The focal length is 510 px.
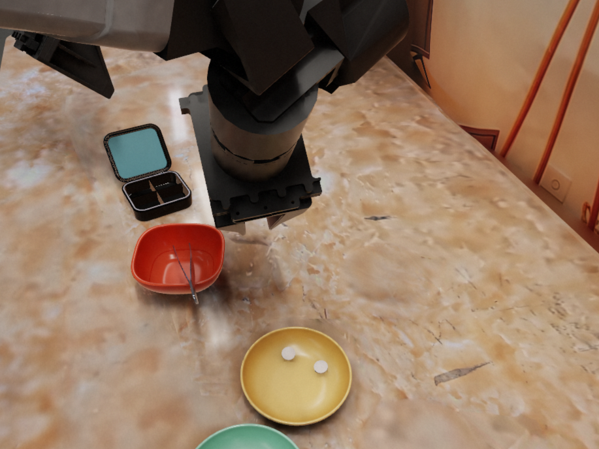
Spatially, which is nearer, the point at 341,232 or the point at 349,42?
the point at 349,42

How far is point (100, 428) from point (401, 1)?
39.3 cm

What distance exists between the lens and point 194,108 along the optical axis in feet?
1.18

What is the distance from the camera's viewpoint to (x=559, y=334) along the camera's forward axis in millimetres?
515

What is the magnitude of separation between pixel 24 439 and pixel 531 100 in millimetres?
682

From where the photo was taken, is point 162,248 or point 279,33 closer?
point 279,33

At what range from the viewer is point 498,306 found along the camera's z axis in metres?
0.54

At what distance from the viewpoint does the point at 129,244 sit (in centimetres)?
59.0

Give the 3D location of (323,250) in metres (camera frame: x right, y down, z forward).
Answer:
(0.028, 0.030, 0.595)

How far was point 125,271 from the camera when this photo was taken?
0.56m

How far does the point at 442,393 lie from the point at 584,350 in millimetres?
163

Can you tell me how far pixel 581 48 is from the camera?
1.902ft

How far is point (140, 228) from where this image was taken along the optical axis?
0.61 meters

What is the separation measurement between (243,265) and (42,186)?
0.30 meters

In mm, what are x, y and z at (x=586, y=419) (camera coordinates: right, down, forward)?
(255, 173, 445)

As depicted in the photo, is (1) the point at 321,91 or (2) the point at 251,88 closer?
(2) the point at 251,88

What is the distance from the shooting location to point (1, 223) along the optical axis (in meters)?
0.61
